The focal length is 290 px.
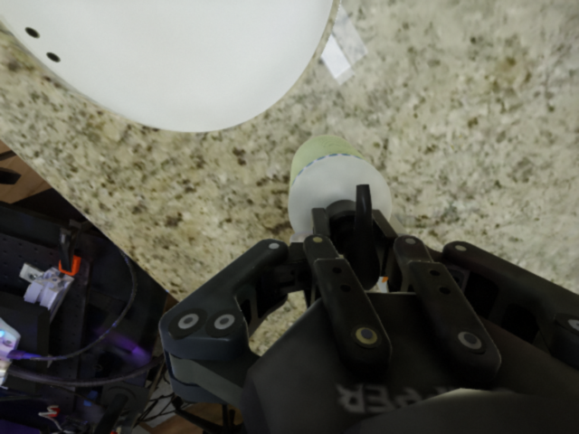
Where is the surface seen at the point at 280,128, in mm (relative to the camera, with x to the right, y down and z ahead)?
(-10, -94, 308)

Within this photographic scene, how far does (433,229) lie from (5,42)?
49.4 centimetres

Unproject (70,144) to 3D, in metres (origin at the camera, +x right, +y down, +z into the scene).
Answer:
(-0.242, -0.080, 0.320)

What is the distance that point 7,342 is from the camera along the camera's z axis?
48.7cm

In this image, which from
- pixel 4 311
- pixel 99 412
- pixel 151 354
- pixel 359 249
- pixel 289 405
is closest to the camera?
pixel 289 405

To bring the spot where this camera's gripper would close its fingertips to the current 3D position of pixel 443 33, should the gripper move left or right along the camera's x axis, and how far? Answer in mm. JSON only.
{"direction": "right", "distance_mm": 113}

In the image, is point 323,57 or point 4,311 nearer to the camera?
point 323,57

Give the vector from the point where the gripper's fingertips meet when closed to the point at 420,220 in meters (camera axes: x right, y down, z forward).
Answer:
(0.125, 0.000, 0.178)

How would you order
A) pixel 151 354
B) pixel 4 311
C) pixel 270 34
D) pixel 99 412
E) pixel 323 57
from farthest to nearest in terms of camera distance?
pixel 99 412 > pixel 151 354 > pixel 4 311 > pixel 270 34 > pixel 323 57

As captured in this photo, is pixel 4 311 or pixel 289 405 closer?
pixel 289 405

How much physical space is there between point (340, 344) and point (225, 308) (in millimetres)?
34

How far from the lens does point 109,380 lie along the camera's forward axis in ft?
1.844

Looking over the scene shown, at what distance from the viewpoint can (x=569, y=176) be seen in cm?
32.2

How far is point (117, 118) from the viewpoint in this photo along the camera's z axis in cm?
31.0

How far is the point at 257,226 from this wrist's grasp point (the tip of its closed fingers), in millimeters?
199

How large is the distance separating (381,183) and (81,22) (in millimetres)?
425

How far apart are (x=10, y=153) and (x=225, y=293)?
770mm

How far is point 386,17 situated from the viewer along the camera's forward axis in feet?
0.877

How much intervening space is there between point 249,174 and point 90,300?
17.67 inches

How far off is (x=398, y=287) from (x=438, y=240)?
0.872 feet

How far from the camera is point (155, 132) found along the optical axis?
0.314m

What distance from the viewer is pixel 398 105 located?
297 mm

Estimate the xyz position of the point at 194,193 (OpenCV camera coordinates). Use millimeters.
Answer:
(-112, -28, 339)

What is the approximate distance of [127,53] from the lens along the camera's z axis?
377mm

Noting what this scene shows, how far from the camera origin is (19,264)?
1.668ft

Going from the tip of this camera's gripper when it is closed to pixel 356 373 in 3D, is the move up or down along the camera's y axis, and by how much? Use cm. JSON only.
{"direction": "down", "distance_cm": 3.2}
